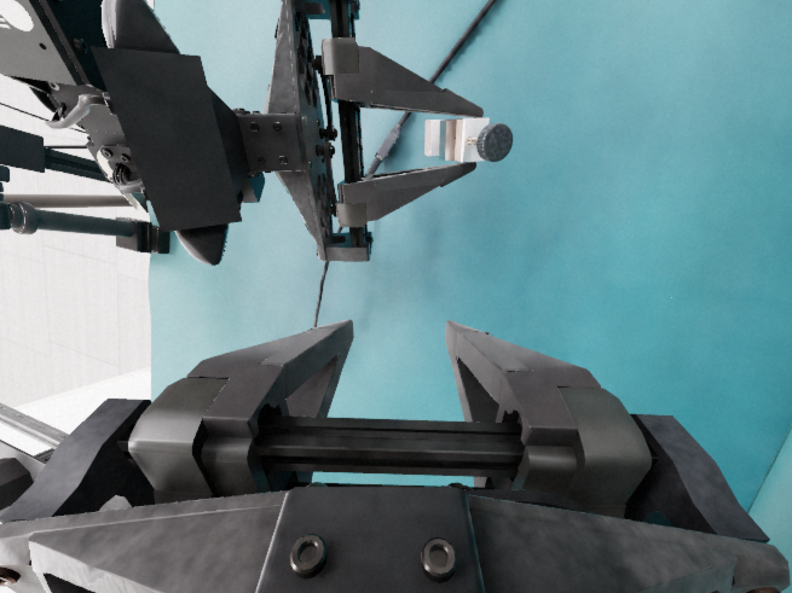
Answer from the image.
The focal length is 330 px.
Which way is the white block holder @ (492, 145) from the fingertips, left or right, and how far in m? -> right by 0.050 m
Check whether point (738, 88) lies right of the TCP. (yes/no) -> yes
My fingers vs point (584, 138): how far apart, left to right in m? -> right by 0.155 m
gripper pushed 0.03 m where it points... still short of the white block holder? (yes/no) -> yes
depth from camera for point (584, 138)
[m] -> 0.274 m
